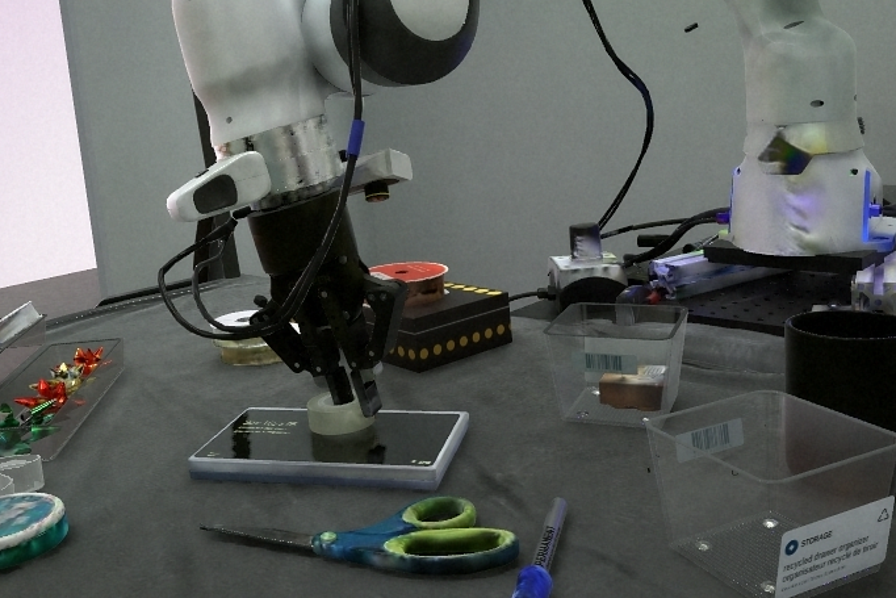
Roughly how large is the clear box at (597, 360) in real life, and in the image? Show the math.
Physical size: about 11.0 cm
Opposite edges: (547, 356), (680, 368)
Size in the image = sqrt((680 - 547)^2 + (368 - 356)^2) = 134 px
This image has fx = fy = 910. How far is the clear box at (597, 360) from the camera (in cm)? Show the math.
Depth = focal length * physical size / size in the image = 910 * 11.0 / 134 = 74.7 cm
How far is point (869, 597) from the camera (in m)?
0.472
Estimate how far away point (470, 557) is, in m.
0.521
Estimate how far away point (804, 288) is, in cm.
104.1
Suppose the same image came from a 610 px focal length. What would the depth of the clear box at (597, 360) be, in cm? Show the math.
Depth = focal length * physical size / size in the image = 610 * 11.0 / 134 = 50.1 cm
